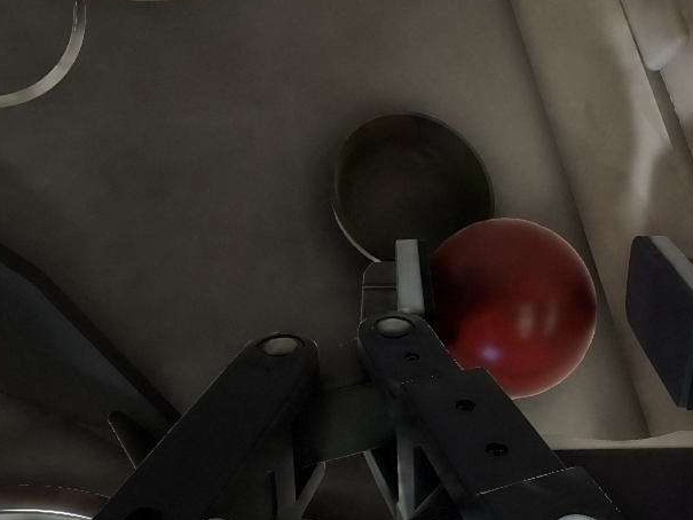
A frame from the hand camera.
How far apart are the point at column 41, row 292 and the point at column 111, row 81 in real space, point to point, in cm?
approx. 7.2 cm
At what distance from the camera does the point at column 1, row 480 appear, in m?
approx. 0.143 m
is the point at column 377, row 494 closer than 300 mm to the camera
yes
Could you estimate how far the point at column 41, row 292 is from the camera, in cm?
approx. 12.1 cm
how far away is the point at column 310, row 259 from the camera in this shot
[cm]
approx. 17.3 cm
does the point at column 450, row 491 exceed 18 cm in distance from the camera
no
